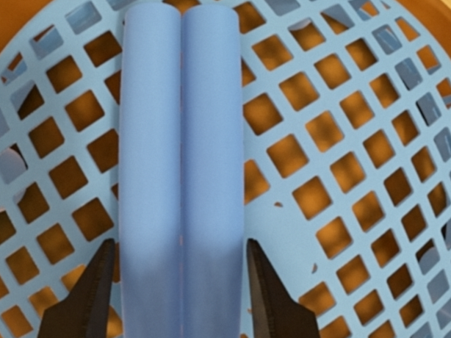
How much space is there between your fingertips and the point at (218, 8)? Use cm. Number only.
8.2
